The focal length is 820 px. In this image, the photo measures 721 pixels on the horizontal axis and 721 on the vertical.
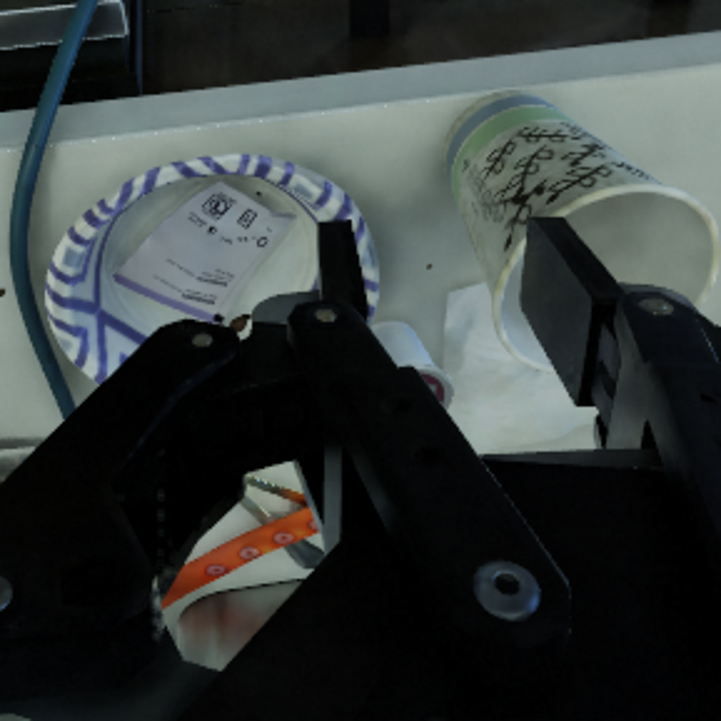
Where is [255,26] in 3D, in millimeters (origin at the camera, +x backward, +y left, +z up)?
(-477, 65, 208)

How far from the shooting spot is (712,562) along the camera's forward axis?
0.08 metres

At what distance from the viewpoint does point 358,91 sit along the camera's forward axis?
14.77 inches

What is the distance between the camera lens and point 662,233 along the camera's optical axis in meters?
0.34

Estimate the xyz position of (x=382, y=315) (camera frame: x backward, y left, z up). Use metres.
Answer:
(-0.452, -0.012, 0.028)

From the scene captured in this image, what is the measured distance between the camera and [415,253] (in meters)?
0.43

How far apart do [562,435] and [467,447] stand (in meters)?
0.47

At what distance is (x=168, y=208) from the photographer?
0.38 meters

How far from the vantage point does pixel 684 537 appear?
0.09 m

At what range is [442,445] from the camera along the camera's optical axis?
0.308ft

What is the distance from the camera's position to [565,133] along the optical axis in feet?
1.08

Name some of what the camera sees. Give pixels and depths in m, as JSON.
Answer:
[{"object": "paper packet", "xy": [188, 270], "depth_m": 0.394}]
